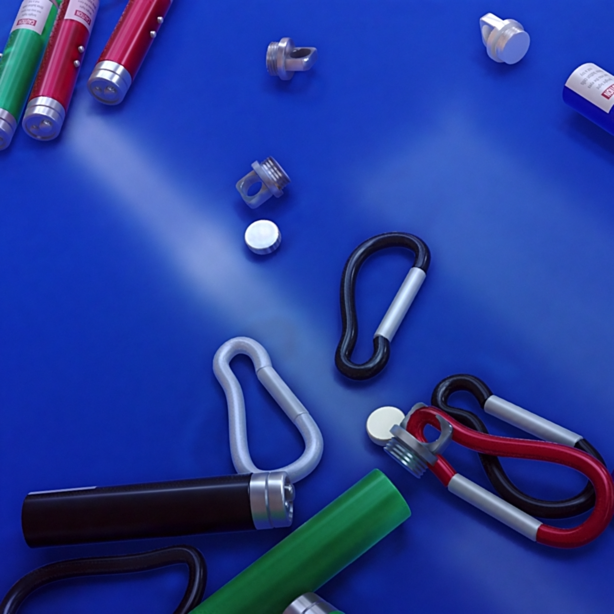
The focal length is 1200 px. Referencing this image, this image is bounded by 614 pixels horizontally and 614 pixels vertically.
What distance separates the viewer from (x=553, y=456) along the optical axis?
253mm

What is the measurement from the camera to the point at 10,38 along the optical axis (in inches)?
15.66

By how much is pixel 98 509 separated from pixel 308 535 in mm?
50

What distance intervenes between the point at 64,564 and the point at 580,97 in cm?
17.8

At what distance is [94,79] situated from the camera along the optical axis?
14.75 inches

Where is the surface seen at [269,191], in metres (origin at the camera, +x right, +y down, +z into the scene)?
(-0.010, -0.032, 0.332)

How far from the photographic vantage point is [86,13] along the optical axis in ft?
1.31

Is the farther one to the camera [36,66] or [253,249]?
[36,66]

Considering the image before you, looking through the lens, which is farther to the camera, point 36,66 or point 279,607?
point 36,66

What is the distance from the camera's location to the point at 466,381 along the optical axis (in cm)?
27.8

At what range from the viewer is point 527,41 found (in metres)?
0.35

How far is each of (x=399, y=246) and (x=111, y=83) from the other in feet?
0.39

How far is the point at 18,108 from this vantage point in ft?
1.25

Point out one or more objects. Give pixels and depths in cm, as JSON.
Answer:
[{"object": "black carabiner", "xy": [352, 371], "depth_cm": 28.8}, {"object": "white carabiner", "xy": [269, 383], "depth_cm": 29.1}, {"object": "black laser pointer", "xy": [188, 514], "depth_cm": 26.5}, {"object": "red cylinder", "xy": [61, 76], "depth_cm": 38.1}, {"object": "green tube", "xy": [290, 565], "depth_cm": 24.8}]

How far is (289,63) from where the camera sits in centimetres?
36.1

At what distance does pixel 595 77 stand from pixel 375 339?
9.5 centimetres

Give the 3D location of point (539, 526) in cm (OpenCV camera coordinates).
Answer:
(4.9, 4.6, 25.0)

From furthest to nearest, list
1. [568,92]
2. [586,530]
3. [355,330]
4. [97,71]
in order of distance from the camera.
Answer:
[97,71]
[568,92]
[355,330]
[586,530]
